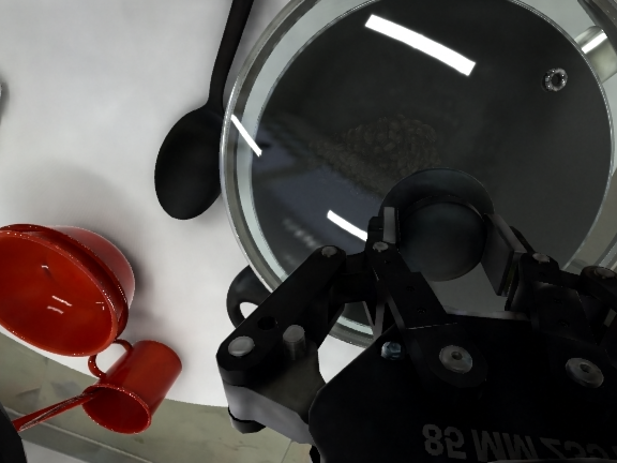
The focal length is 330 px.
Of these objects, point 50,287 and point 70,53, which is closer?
point 70,53

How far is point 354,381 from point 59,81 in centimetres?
41.7

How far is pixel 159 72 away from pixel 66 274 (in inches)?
10.72

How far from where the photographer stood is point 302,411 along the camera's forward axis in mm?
74

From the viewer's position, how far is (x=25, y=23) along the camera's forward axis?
0.339 meters

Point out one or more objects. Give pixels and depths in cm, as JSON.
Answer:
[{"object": "black serving spoon", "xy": [185, 143], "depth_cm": 34.5}, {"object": "red bowl", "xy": [96, 251], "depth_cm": 37.9}, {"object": "red mug", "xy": [121, 406], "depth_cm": 47.7}]

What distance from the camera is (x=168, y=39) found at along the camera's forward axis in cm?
31.7

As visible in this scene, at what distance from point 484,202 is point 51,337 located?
496mm

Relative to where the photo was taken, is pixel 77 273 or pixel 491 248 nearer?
pixel 491 248

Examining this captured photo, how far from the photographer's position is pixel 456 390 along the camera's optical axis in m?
0.060

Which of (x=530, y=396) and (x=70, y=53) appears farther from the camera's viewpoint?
(x=70, y=53)

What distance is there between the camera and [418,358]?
70mm

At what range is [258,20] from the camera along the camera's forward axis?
0.965 feet

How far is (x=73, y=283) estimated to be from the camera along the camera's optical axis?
17.46 inches

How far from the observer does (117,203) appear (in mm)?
404

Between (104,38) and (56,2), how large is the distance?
4.6cm

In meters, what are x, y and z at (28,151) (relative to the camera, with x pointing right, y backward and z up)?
(-0.295, -0.398, 0.085)

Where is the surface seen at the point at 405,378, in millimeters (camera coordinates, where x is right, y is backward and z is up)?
(22, -72, -33)
